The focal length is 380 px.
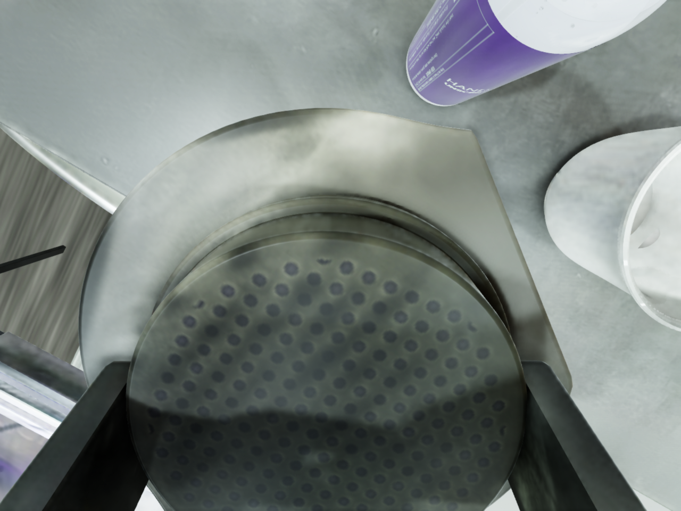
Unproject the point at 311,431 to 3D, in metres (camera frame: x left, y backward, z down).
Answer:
(0.005, -0.064, 0.029)

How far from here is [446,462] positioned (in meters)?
0.065

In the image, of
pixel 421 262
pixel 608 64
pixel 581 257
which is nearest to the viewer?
pixel 421 262

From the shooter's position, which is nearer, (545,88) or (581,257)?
(581,257)

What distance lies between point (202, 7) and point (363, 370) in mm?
239

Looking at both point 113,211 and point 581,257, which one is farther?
point 113,211

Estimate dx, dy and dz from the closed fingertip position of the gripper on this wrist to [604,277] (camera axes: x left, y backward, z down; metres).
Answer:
(-0.134, -0.109, -0.014)

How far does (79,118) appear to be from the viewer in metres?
0.234

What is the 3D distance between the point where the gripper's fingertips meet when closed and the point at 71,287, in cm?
139.4

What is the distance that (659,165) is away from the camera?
0.143 metres

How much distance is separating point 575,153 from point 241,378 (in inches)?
9.92

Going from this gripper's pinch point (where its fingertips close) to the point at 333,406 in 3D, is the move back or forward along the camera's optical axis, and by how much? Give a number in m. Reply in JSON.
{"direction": "back", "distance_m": 0.019}

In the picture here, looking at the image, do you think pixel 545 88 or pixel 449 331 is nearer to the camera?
pixel 449 331

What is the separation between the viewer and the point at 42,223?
1.138 meters

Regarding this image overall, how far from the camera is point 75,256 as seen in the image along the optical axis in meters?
1.164

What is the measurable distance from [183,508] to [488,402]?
57 millimetres

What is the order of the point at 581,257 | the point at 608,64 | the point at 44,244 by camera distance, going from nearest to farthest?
the point at 581,257 → the point at 608,64 → the point at 44,244

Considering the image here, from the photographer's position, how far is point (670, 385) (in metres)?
0.278

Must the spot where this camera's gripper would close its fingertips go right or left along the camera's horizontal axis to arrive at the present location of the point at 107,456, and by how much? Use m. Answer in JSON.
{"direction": "left", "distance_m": 0.033}

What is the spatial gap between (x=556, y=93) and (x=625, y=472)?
0.960ft

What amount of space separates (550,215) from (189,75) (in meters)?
0.227

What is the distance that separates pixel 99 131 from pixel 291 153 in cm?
22.7

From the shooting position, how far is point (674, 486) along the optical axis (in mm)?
302

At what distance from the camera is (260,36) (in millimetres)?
221

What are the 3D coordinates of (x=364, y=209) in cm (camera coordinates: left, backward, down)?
(-0.4, -6.6, -0.8)

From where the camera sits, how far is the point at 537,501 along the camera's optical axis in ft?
0.197

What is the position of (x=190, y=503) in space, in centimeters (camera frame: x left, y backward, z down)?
(2.7, -6.8, 4.4)
